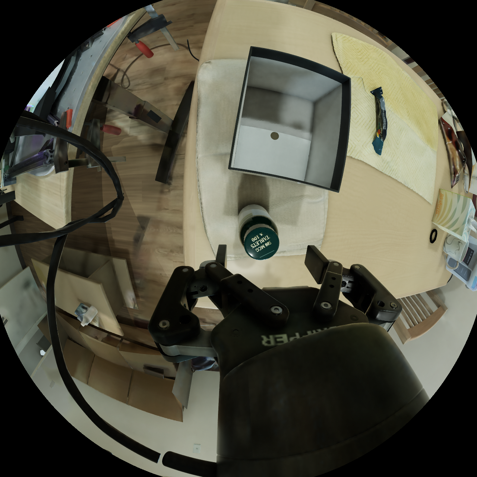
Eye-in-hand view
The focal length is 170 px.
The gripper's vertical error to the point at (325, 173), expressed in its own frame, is 3.2 inches up.
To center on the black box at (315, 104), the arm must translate right.
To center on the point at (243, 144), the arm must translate left.
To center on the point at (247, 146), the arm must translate left.
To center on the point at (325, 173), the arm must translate right.
